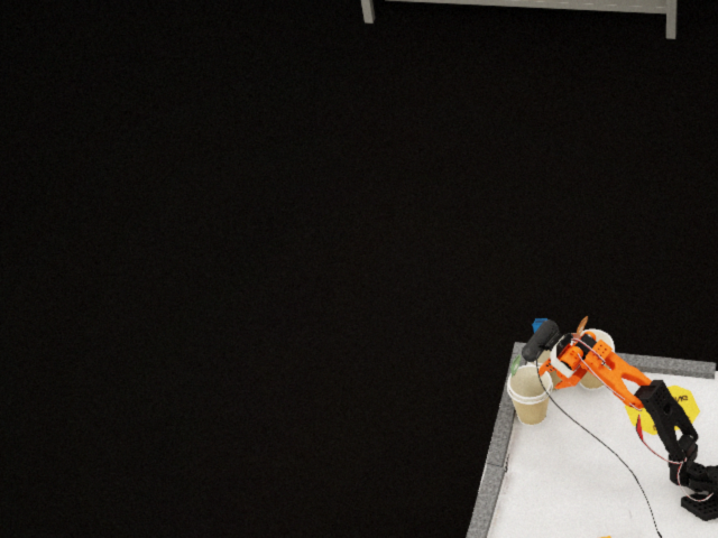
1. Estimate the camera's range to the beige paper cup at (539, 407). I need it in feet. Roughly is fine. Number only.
9
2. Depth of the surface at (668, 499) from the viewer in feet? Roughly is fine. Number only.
9
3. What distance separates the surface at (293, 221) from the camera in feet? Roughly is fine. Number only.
14
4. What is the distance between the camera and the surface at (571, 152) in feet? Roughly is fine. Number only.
15
